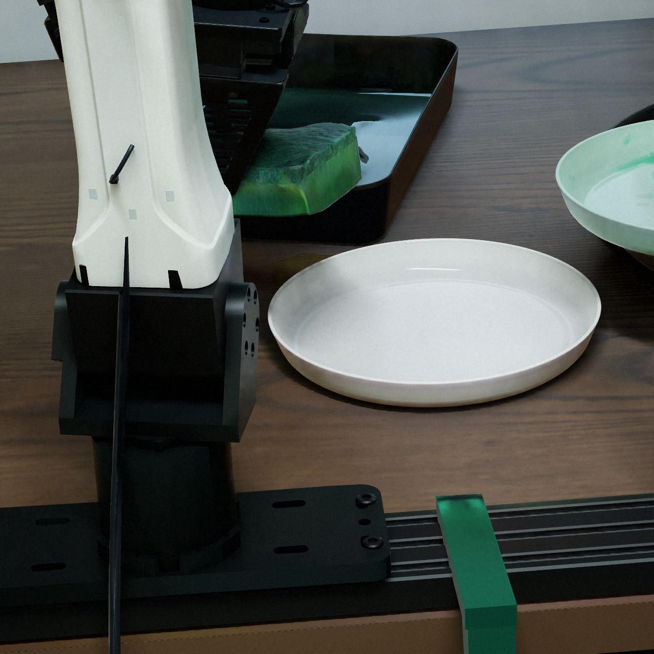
the spot at (475,630) distance to camera: 1.04 meters
the white plate located at (515,336) or the spot at (34,613) nearer camera: the spot at (34,613)
farther from lens, the spot at (20,93) or the spot at (498,342): the spot at (20,93)
dist the white plate located at (515,336) to the spot at (95,507): 0.31 meters
range offset the spot at (646,169) behind the spot at (95,507): 0.24 meters
the spot at (409,258) range from camera: 1.40 meters
